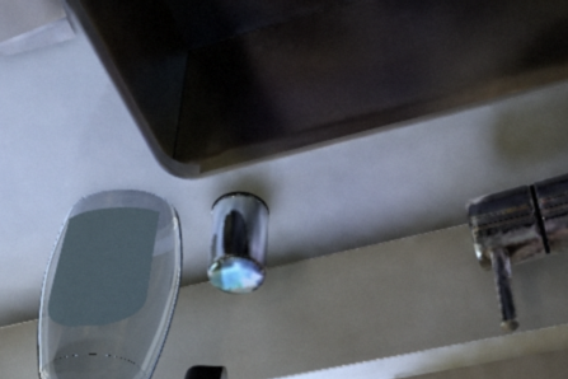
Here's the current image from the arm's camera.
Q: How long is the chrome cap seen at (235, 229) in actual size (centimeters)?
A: about 7 cm
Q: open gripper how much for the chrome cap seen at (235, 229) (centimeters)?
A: about 4 cm
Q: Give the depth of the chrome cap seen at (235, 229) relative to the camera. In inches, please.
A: about 22 in
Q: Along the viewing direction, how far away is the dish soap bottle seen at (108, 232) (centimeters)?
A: about 54 cm
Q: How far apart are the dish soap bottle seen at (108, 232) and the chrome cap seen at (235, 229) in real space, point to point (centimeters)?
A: about 8 cm
